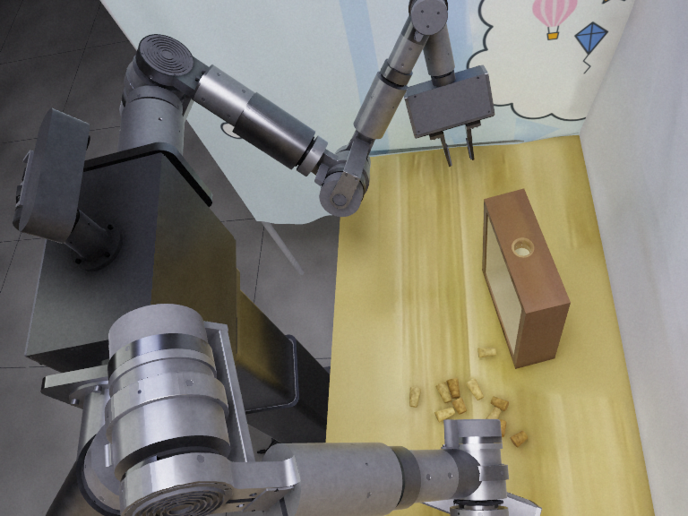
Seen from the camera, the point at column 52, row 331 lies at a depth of 73.6cm.
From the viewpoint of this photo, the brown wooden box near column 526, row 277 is 94.9cm away.
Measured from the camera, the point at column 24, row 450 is 219.5cm away.
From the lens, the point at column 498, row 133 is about 137.8cm away.
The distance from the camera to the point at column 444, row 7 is 90.0cm.
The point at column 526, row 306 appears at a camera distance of 92.7cm.
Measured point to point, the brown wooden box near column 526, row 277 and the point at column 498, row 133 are 54.0cm apart.
